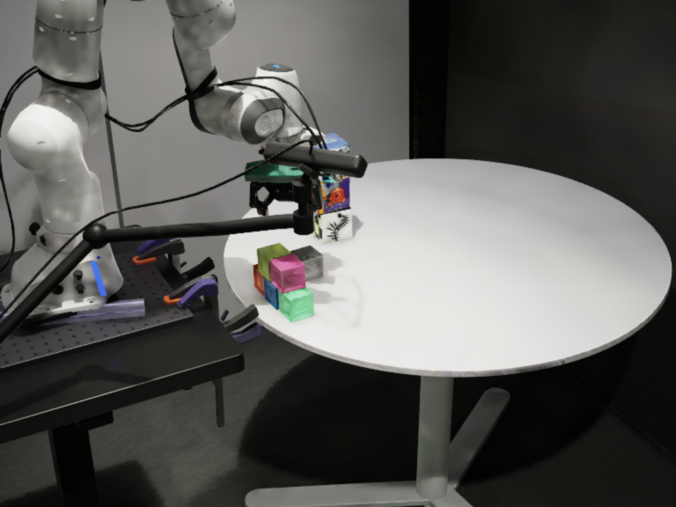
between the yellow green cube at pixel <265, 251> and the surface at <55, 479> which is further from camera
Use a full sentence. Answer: Between the surface at <55, 479> and the yellow green cube at pixel <265, 251>, the one that lies farther from the camera is the surface at <55, 479>.
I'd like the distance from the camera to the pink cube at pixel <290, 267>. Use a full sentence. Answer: Along the camera's viewing axis, the pink cube at pixel <290, 267> is 2.15 m out.
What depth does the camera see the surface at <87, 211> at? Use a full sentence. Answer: Relative to the camera, the surface at <87, 211> sits at a depth of 1.94 m.
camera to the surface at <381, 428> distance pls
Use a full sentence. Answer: The range from the camera to the surface at <381, 428> is 3.04 m.
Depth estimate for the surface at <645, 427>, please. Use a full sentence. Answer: From where the picture was taken, the surface at <645, 427> is about 2.95 m away.
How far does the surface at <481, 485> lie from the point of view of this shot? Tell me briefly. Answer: The surface at <481, 485> sits 2.82 m from the camera.
